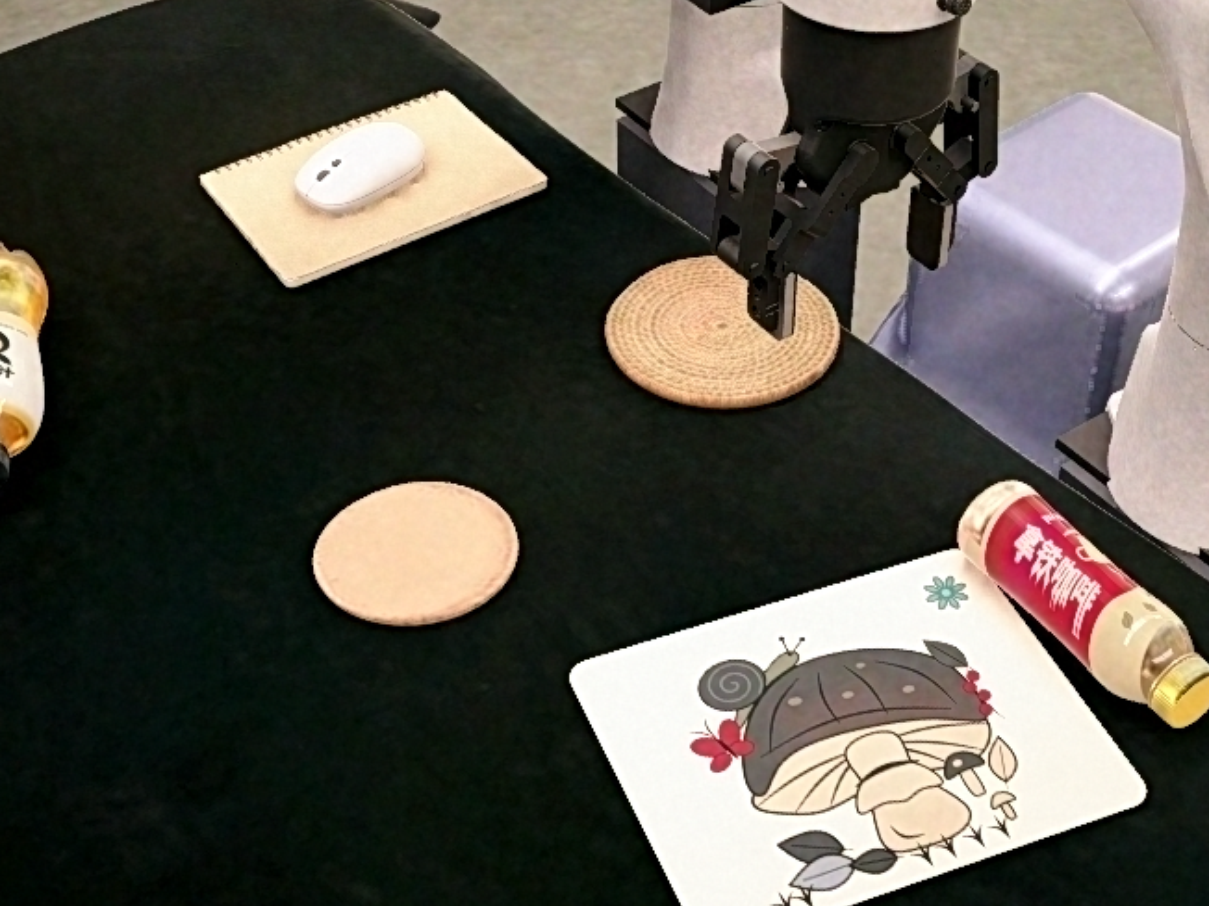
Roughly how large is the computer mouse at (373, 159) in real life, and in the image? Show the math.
Actual span ≈ 10.0 cm
Edge pixels: (300, 196), (418, 137)
Span in the image = sqrt((418 - 300)^2 + (196 - 137)^2) = 132 px
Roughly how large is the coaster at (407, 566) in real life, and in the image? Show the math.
Actual span ≈ 12.3 cm
Edge pixels: (313, 553), (517, 553)
Span in the image = 517 - 313 = 204 px
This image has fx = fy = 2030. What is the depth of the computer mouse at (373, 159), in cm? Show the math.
Depth = focal length * actual span / span in the image = 2030 * 10.0 / 132 = 153.8 cm
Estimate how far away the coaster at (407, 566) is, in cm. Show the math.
Depth = focal length * actual span / span in the image = 2030 * 12.3 / 204 = 122.4 cm
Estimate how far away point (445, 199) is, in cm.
150.2
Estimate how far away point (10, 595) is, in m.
1.21
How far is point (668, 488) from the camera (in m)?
1.28
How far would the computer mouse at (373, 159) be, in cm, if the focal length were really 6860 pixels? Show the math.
Depth = focal length * actual span / span in the image = 6860 * 10.0 / 132 = 519.7 cm
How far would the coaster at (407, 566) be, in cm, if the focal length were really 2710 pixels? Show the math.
Depth = focal length * actual span / span in the image = 2710 * 12.3 / 204 = 163.4 cm
